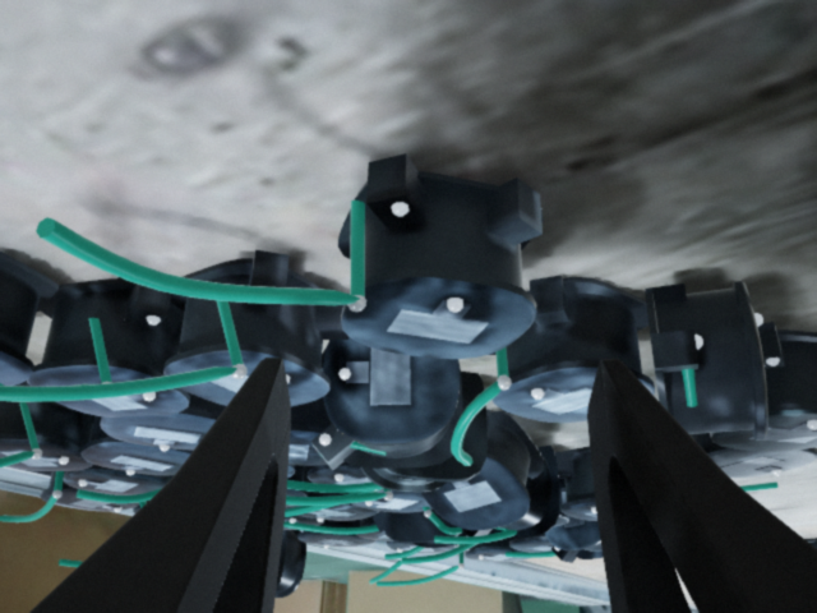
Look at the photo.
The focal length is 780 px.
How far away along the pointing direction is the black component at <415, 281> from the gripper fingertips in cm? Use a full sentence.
Depth-wise, along the approach, the black component at <415, 281> lies in front of the fingers by 1.2 centimeters.
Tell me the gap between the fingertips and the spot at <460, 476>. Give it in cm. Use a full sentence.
The spot at <460, 476> lies roughly 8.8 centimeters from the fingertips.
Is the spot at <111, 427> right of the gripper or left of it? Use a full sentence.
To bring the tool in line with the spot at <111, 427>, nudge it left.
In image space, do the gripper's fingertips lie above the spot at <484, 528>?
Yes.
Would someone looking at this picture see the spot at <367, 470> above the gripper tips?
No.
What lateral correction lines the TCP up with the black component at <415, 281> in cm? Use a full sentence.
The off-center distance of the black component at <415, 281> from the gripper centerline is 0.4 centimeters to the left.
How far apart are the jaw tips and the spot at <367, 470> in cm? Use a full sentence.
The separation between the fingertips and the spot at <367, 470> measures 10.1 centimeters.
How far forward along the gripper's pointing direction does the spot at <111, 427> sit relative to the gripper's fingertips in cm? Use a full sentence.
Counting only the direction the gripper points, the spot at <111, 427> is ahead of the jaw tips by 4.2 centimeters.
